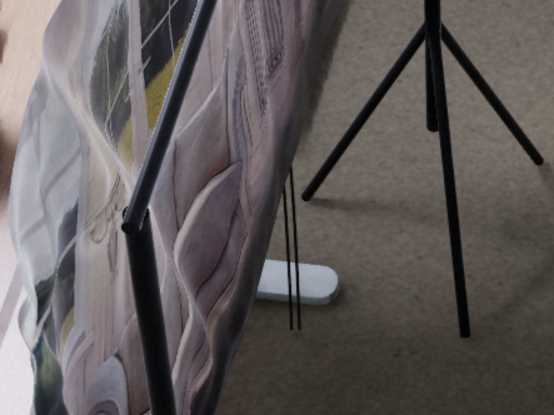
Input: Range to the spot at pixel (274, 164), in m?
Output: Close to 3.7 m.
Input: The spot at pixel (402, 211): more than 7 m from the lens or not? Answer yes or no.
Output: No.
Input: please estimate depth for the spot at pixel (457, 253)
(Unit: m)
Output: Looks like 4.4 m.
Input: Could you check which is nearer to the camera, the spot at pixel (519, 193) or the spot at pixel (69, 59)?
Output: That would be the spot at pixel (69, 59).
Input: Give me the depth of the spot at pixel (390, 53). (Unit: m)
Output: That's 5.0 m.
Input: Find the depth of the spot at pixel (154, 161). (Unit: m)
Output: The camera is 2.5 m from the spot at pixel (154, 161).
